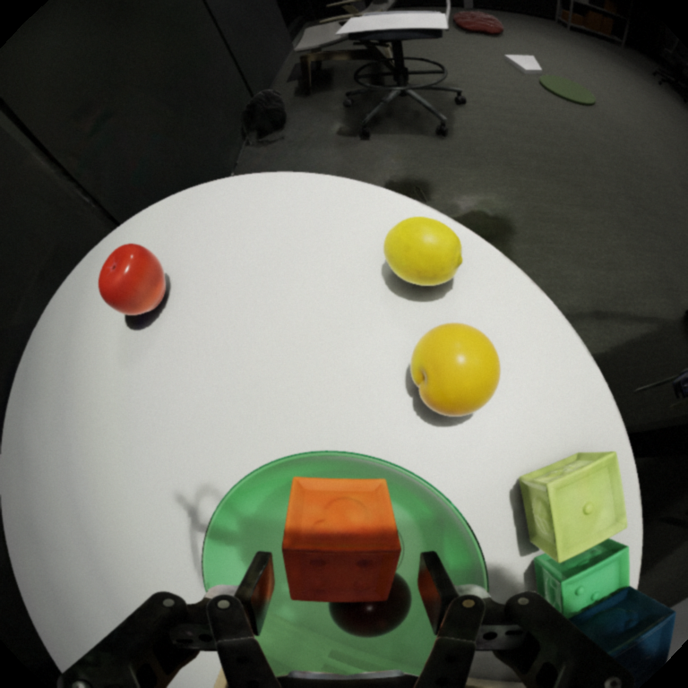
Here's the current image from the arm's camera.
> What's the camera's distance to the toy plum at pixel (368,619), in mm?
The toy plum at pixel (368,619) sits about 127 millimetres away.
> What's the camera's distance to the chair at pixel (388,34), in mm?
The chair at pixel (388,34) sits about 861 millimetres away.
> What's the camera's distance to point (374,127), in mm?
Point (374,127) sits about 1413 millimetres away.
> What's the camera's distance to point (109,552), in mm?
Point (109,552) sits about 229 millimetres away.
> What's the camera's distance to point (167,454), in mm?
Point (167,454) sits about 251 millimetres away.
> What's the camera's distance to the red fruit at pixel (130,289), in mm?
The red fruit at pixel (130,289) sits about 256 millimetres away.
